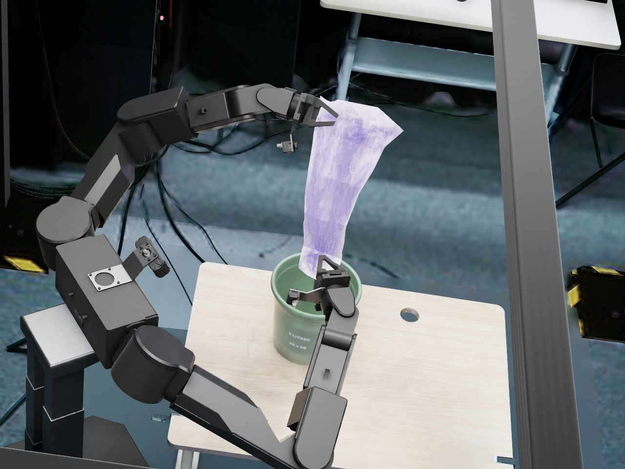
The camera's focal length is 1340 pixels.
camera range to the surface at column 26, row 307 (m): 4.11
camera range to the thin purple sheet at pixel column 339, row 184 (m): 2.95
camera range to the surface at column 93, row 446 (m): 3.45
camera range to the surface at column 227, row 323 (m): 3.30
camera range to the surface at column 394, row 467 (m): 3.05
